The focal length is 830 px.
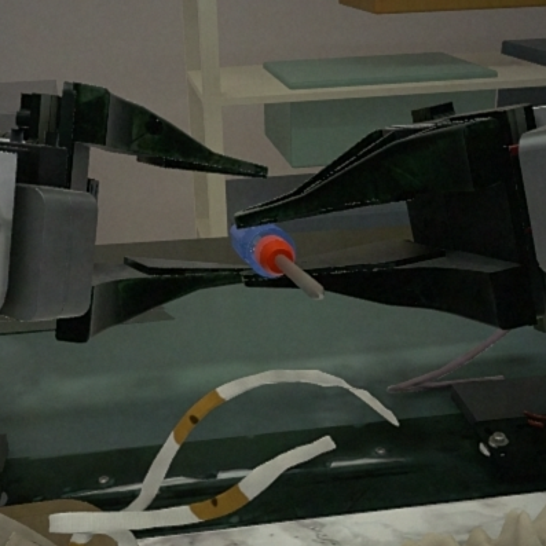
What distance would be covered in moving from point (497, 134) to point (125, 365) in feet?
2.257

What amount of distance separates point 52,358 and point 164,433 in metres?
0.214

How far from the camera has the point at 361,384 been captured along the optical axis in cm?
85.4

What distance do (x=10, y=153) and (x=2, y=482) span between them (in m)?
0.497

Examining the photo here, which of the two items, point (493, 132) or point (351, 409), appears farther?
point (351, 409)

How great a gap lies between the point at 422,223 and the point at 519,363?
57.3 centimetres

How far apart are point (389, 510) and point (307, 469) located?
0.279 ft

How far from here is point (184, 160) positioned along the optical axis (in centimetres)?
36.2

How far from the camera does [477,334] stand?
953 millimetres

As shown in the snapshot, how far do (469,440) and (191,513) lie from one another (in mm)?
451

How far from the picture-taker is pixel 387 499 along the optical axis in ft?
2.215

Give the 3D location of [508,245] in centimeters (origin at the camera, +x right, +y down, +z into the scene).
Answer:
(8.1, -1.0, 28.8)

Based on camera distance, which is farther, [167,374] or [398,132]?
[167,374]

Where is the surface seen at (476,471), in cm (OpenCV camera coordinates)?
(17.4, 16.9, 70.9)

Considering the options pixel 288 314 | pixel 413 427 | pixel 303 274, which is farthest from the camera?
pixel 288 314

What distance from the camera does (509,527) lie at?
590 millimetres

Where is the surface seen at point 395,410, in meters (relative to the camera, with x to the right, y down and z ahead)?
(0.119, 0.134, 0.806)

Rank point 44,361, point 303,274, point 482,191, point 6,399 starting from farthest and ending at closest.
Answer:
point 44,361 → point 6,399 → point 482,191 → point 303,274

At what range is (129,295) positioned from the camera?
347 mm

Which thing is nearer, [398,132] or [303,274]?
[303,274]

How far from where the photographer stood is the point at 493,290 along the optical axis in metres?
0.283

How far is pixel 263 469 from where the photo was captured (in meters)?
0.389

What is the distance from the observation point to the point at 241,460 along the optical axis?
73.1 cm
